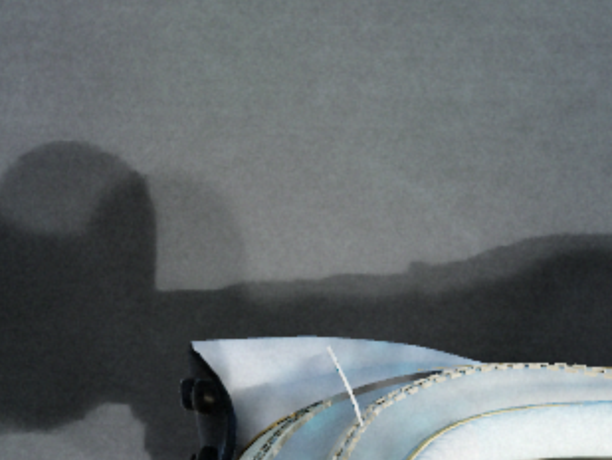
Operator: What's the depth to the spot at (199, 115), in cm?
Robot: 34.8 centimetres.
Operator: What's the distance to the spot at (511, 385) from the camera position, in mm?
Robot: 132 millimetres.
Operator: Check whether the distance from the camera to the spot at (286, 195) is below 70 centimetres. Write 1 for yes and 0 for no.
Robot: 1
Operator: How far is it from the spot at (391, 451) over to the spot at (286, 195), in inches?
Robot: 9.7 inches.
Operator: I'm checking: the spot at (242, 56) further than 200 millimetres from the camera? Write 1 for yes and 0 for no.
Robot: 1
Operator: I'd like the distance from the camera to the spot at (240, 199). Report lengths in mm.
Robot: 349 millimetres.
